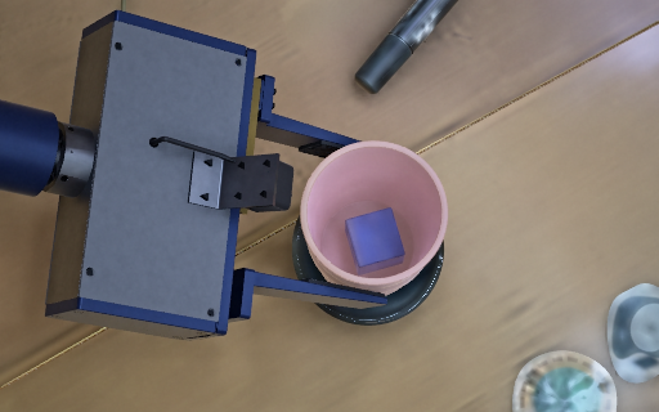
What's the depth to the spot at 391,195 in inches? Approx. 36.2 inches
How far from the camera would you say the black marker pen at pixel 421,13 is in inches? Approx. 38.6 inches
i need the depth for the purple cube at pixel 371,231
(in inches) Approx. 35.8 inches
Please determine how far apart the spot at 312,249 and the black marker pen at pixel 421,13 are. (in inches) Approx. 8.5 inches
Determine the distance from the spot at 411,283 to the purple cube at pixel 371,231. (in inches) Approx. 2.1 inches
